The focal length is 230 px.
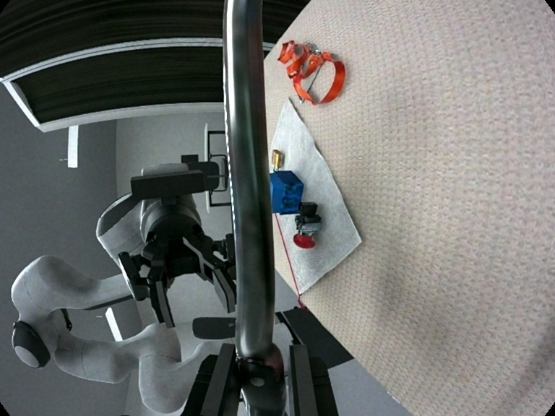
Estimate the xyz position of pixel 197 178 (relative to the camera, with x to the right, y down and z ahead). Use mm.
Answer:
(-97, -36, 272)

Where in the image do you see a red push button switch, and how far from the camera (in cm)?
(304,220), 35.2 cm

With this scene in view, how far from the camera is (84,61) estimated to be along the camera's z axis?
19.95 inches

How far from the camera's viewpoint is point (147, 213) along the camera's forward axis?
0.895 feet

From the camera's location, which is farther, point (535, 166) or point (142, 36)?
point (142, 36)

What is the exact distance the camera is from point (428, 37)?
0.143 meters

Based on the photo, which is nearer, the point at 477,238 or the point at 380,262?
the point at 477,238

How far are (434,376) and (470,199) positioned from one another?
0.178 metres

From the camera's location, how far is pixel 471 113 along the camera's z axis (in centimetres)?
12.7

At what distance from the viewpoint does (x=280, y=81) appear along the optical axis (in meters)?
0.493

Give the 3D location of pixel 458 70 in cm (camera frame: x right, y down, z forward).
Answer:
(14.9, -11.3, 12.7)

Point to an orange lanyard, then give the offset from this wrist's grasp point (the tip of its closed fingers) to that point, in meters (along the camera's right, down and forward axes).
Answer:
(304,81), offset (0.054, -0.294, 0.302)

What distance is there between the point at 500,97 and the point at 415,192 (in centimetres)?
12.0

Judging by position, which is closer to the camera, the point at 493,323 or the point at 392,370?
the point at 493,323

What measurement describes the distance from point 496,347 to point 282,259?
1.588 feet

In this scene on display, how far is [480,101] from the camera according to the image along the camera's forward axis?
11.6cm

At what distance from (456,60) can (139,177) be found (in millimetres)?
349

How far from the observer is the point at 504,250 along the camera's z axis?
0.360 feet

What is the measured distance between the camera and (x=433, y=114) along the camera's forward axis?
0.163 m
